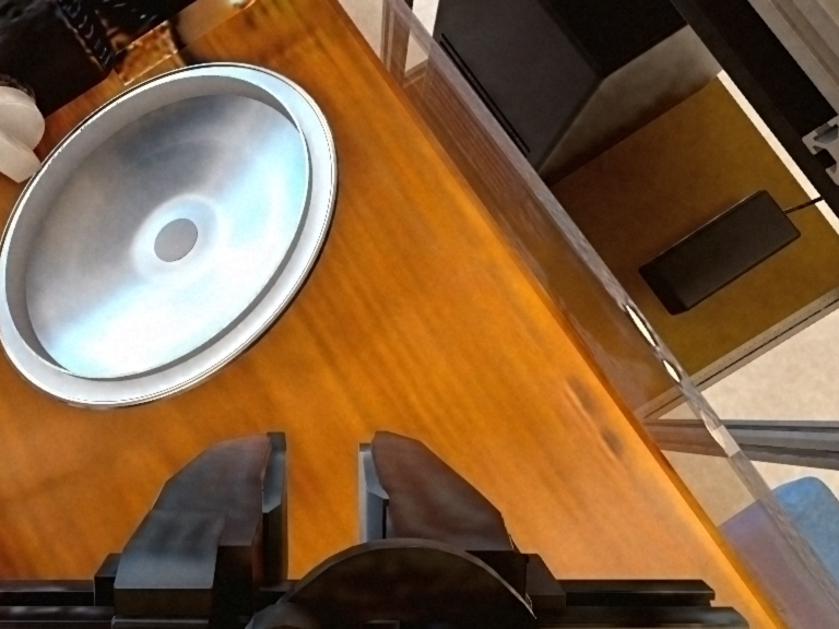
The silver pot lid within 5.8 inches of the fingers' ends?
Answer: Yes
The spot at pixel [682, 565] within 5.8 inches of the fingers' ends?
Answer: Yes
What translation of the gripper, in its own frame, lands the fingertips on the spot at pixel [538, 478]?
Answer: Right 2.2 inches, down 0.6 inches, forward 1.9 inches
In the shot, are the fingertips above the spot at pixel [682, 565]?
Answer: Yes
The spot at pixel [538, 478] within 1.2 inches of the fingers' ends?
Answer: No
